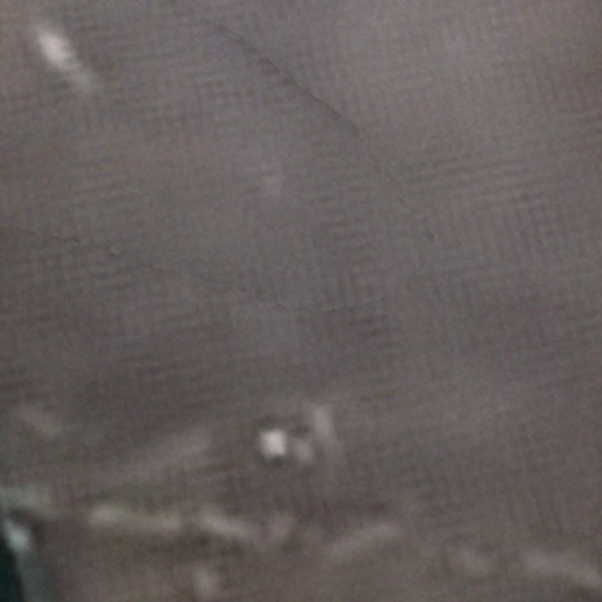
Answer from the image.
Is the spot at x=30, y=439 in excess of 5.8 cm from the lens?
Yes
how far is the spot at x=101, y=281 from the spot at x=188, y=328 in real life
0.8 cm
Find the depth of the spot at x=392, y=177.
11.6 cm
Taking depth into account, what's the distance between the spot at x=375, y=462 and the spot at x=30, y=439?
2.6 cm
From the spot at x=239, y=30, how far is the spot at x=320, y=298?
2.4 cm
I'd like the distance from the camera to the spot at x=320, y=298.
11.1 cm
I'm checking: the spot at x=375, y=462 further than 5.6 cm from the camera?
Yes
